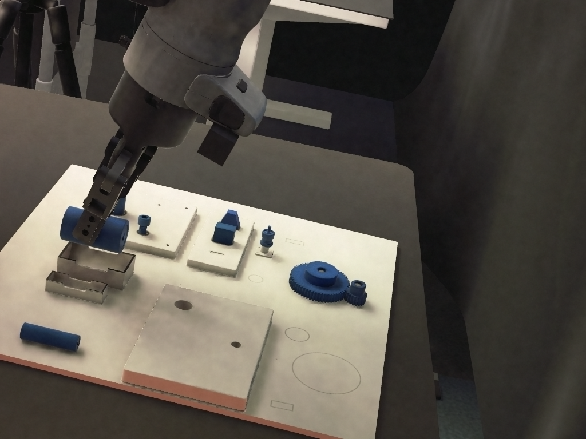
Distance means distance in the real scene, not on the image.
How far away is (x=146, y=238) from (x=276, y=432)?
0.992 ft

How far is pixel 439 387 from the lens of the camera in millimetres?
2563

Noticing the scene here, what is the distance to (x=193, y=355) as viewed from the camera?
0.98m

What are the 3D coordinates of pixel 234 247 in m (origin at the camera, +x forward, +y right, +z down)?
(1.173, -0.060, 0.029)

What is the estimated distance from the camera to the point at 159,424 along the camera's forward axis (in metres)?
0.92

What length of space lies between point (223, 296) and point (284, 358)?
10.9 centimetres

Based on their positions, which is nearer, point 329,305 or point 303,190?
point 329,305

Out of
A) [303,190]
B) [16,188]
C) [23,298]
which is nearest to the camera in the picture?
[23,298]

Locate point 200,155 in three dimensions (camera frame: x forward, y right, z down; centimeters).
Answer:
(139.9, -11.5, -7.9)

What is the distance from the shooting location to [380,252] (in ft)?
4.09

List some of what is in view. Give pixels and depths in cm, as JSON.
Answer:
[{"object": "blue block", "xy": [222, 235], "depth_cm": 117.2}, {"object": "large blue gear", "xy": [306, 275], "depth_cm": 113.8}, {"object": "small blue cylinder", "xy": [40, 335], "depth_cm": 96.3}]

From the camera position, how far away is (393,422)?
3.220ft

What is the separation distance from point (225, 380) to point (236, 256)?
0.742ft

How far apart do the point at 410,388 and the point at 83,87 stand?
1.95 metres

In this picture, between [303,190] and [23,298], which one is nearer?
[23,298]

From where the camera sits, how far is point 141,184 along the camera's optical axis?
1.28 metres

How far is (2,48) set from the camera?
1.54 meters

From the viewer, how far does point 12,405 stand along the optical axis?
35.47 inches
